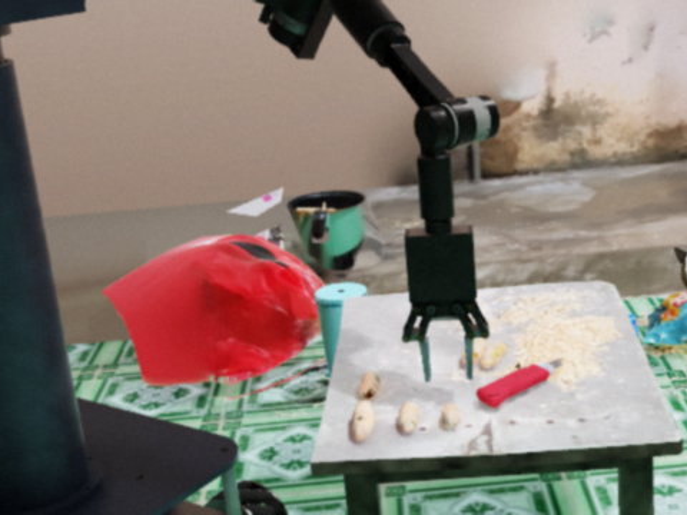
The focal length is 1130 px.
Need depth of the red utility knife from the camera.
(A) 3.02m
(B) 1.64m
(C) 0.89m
B

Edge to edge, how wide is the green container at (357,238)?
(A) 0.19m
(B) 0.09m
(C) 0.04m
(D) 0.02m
A

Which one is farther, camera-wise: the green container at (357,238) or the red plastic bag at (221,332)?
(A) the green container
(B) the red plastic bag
A

